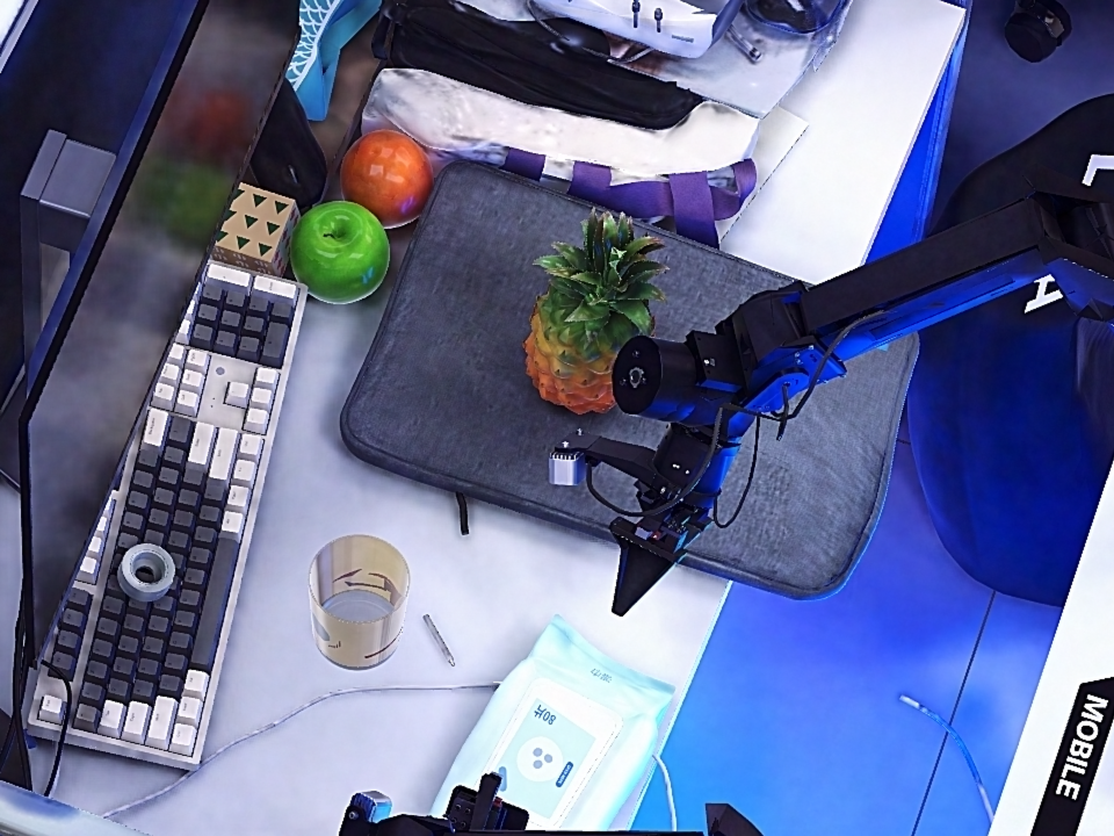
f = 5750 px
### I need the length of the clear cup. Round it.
Measured end to end, the clear cup is approximately 0.1 m.

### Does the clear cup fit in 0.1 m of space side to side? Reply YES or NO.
YES

